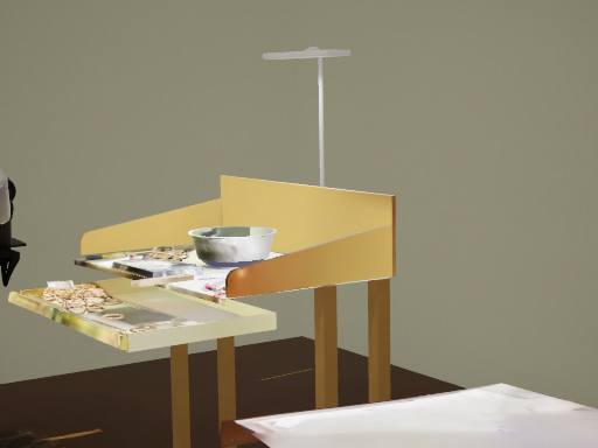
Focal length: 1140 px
Operator: How far is the steel bowl at (252, 250) from me, looking through this camera?
[A] 2.98 metres
[B] 5.40 metres
Robot: A
Operator: How far is the long thin metal rod at (119, 254) from me, looking through this camera?
[A] 1.87 metres
[B] 0.64 metres
[C] 1.10 metres
[D] 3.19 metres
Robot: D
Operator: How far is the point at (150, 314) from me, looking through this camera?
[A] 1.72 metres
[B] 1.03 metres
[C] 2.88 metres
[D] 0.62 metres
Robot: C
